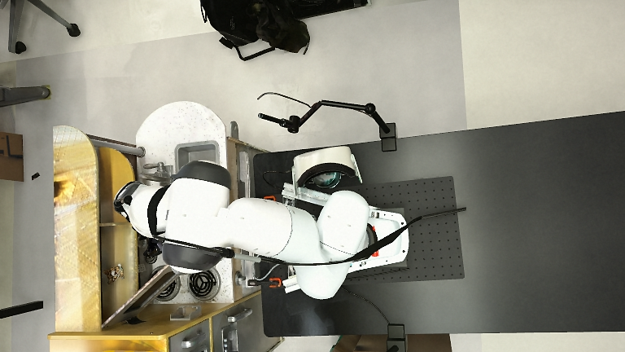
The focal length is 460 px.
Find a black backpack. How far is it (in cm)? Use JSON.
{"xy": [281, 38], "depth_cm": 222.3}
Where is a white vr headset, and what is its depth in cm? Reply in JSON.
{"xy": [308, 163], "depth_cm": 134.4}
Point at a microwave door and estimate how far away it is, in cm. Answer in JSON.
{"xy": [124, 311], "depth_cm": 139.4}
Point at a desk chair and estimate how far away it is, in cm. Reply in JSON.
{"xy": [19, 6], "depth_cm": 257.5}
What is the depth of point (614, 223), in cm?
128.1
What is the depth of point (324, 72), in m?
2.26
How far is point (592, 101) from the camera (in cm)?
195.7
